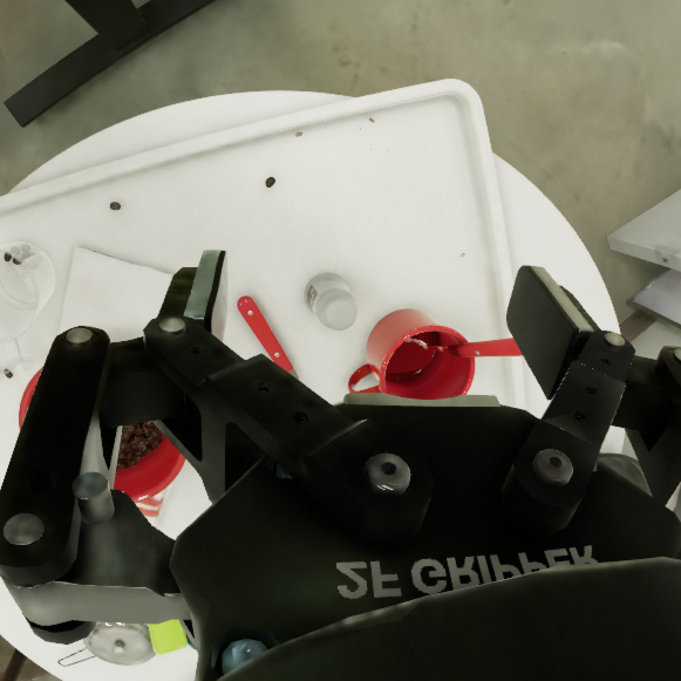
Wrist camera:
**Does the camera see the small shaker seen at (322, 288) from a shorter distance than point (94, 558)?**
no

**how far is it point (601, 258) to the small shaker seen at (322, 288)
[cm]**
about 118.9 cm

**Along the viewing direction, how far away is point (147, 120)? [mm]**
about 464 mm

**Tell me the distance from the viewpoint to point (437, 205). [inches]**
about 21.2 in

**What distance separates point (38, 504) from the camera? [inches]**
about 2.8 in

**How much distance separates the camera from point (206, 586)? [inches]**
about 2.7 in

